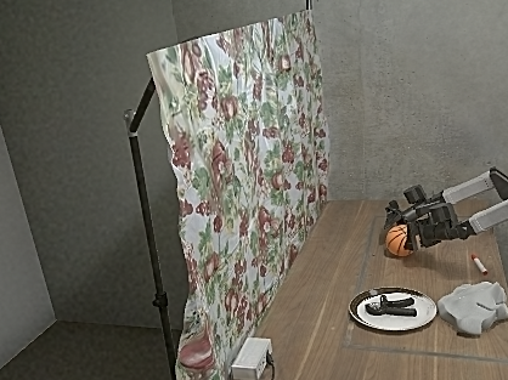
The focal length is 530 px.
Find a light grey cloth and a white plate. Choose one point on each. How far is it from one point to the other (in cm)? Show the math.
Light grey cloth: at (473, 316), depth ≈ 149.3 cm
White plate: at (402, 322), depth ≈ 158.2 cm
Difference in the image plane ≈ 17.6 cm
Depth difference = 158.2 - 149.3 = 8.9 cm
Distance = sqrt(difference in the image plane^2 + depth difference^2) = sqrt(17.6^2 + 8.9^2) = 19.7 cm
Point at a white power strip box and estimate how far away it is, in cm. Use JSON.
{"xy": [247, 356], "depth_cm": 143.2}
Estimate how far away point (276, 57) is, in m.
1.816
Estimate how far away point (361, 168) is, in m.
2.588
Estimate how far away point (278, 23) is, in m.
1.792
